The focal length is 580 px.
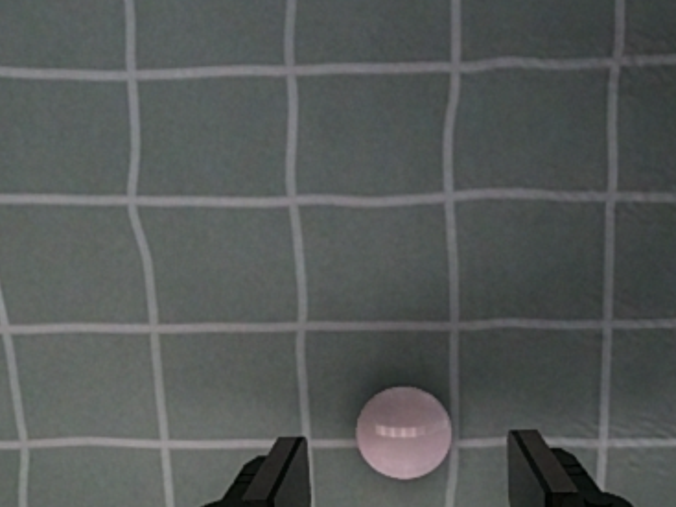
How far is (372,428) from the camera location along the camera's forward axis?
173 mm

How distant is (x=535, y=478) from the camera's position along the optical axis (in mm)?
113

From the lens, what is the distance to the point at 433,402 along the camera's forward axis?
0.172 meters

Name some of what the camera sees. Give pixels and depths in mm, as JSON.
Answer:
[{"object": "small white disc", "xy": [387, 424], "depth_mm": 171}]

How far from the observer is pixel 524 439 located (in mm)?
132

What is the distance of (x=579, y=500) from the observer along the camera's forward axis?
0.100 meters

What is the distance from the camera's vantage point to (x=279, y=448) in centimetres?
13.8

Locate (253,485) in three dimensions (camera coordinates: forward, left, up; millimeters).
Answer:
(119, 17, -50)

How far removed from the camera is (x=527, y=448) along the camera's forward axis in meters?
0.127

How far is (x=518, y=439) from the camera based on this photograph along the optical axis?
0.133 metres

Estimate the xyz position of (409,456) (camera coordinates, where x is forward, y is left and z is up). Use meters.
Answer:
(0.171, -0.022, -0.064)
